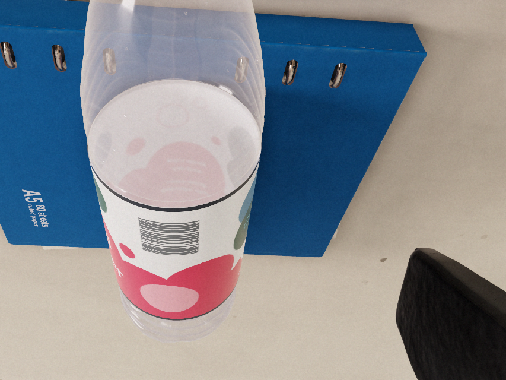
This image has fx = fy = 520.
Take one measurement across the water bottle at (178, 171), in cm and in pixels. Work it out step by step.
True span ≈ 5.6 cm
Edges: (91, 171), (257, 171)
Span in pixels = 257 − 91 = 166 px
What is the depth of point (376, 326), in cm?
41.3
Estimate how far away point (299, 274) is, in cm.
35.4
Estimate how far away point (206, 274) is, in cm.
20.8
